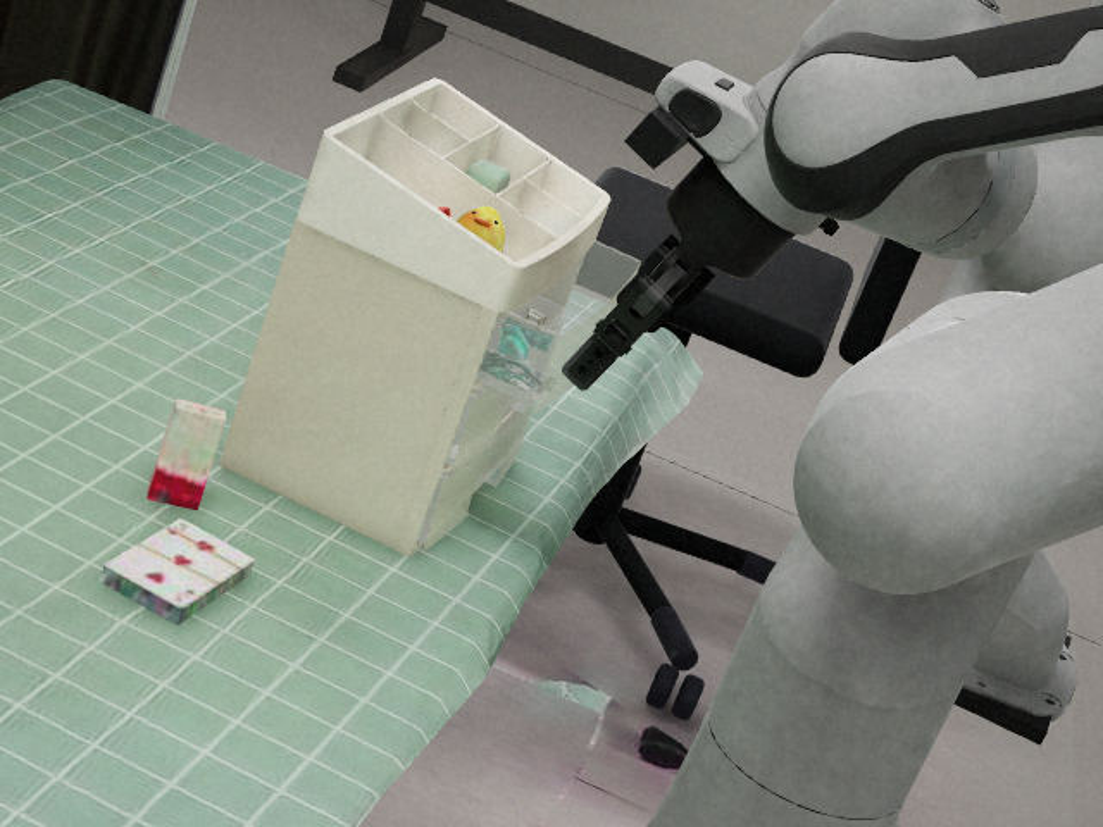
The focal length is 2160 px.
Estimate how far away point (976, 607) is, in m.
1.060
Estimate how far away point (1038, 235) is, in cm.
136.8
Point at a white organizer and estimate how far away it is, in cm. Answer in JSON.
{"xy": [436, 383], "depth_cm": 140.0}
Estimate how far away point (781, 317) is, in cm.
281.6
